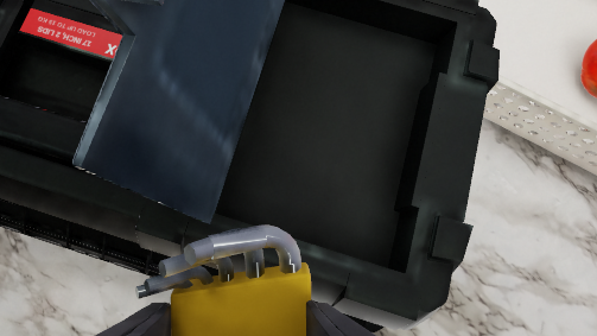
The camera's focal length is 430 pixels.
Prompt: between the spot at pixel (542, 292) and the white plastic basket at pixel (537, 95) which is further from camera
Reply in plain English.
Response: Farther: the spot at pixel (542, 292)

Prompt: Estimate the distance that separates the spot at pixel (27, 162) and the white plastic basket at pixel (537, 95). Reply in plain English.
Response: Around 370 millimetres.

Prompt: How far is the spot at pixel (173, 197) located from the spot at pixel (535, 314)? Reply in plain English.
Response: Roughly 388 millimetres in a straight line.

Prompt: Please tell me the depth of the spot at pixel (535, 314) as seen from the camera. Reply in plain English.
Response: I'd estimate 420 millimetres.

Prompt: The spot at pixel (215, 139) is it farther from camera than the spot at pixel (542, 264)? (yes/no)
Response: No

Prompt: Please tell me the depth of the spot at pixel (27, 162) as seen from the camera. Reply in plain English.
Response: The depth is 194 millimetres.

